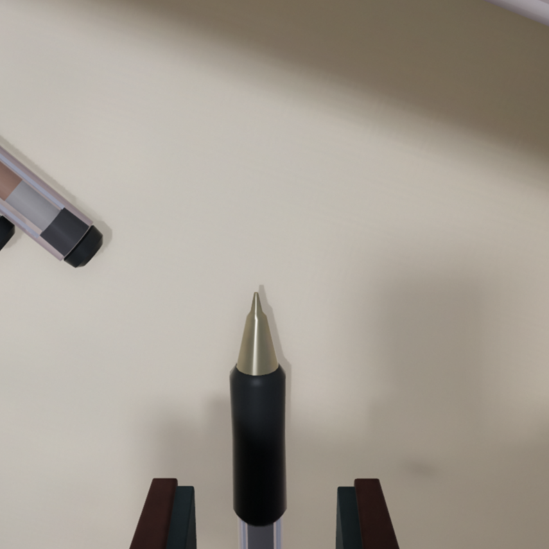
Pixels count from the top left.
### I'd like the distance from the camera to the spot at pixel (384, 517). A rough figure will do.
0.16 metres

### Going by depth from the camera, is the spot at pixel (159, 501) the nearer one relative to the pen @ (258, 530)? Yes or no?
Yes

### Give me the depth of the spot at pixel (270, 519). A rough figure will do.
0.20 metres

